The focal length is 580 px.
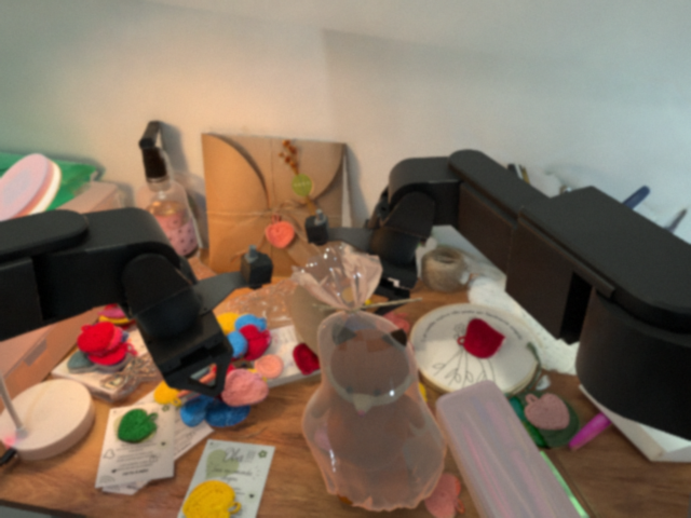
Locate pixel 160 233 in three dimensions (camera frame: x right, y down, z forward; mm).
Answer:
(-153, -21, 479)

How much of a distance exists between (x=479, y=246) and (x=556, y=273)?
13.5cm

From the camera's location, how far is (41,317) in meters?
0.44

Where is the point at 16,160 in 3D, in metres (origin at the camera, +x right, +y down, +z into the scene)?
(-0.474, -0.142, 0.833)

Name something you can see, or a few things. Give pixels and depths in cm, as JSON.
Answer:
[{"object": "translucent plastic bag", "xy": [366, 400], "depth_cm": 47.2}, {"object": "white printed card", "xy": [161, 459], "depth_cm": 61.5}, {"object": "pale green card", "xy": [247, 487], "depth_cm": 59.0}]

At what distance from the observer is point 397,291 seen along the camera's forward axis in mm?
676

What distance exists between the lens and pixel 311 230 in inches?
26.15

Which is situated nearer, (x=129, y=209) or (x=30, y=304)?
(x=30, y=304)

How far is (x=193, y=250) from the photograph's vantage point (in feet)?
2.89

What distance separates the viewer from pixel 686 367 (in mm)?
384

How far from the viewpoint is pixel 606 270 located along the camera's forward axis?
0.41 m

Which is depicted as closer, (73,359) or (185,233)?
(73,359)

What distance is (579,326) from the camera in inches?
19.11

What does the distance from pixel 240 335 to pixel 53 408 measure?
0.729 ft

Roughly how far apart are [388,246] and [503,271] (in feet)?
0.47

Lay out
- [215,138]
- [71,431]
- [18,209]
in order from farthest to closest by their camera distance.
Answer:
1. [215,138]
2. [71,431]
3. [18,209]

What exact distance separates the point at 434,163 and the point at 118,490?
477mm

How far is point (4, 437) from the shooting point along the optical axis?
623 millimetres
